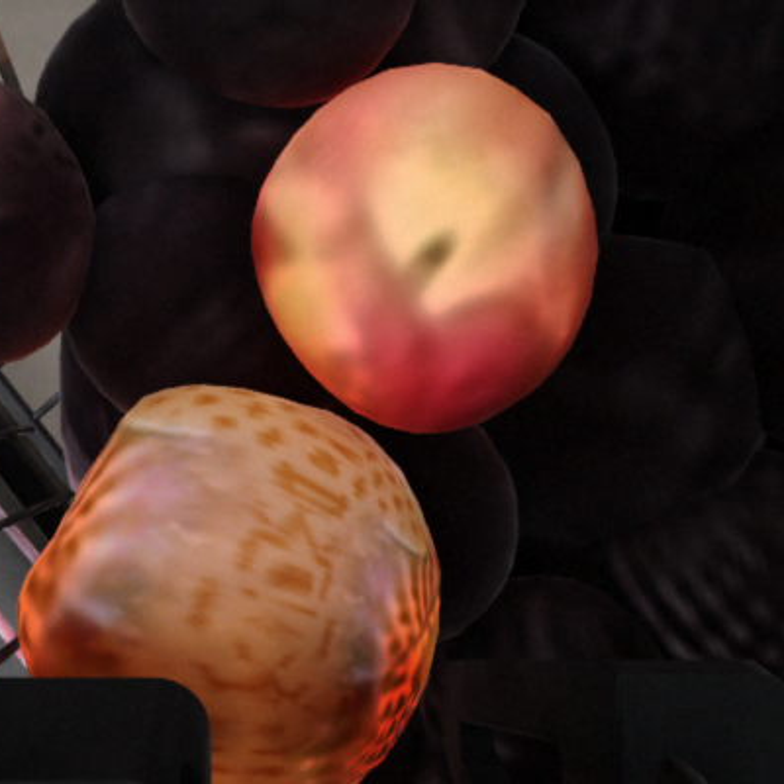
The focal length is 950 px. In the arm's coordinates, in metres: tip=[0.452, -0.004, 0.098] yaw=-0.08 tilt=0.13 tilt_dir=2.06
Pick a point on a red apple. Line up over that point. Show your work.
Red apple: at (451, 283)
Spot straight below the gripper: (238, 609)
Gap right in the image ~ 0.047 m
Gap up in the image ~ 0.077 m
Image right, in the arm's axes = (cos(yaw), sin(yaw)) = (cos(-0.08), sin(-0.08)) = (0.997, -0.080)
Image up, in the arm's axes = (-sin(yaw), cos(yaw)) = (0.080, 0.997)
Move = gap right * image right + gap up * image up = 0.047 * (0.997, -0.080) + 0.077 * (0.080, 0.997) = (0.053, 0.073) m
Goal = tip + move = (0.452, -0.004) + (0.053, 0.073) = (0.505, 0.069) m
Distance to move = sqrt(0.053**2 + 0.073**2) = 0.090 m
Already lined up (within 0.02 m)? 0.090 >= 0.02, so no
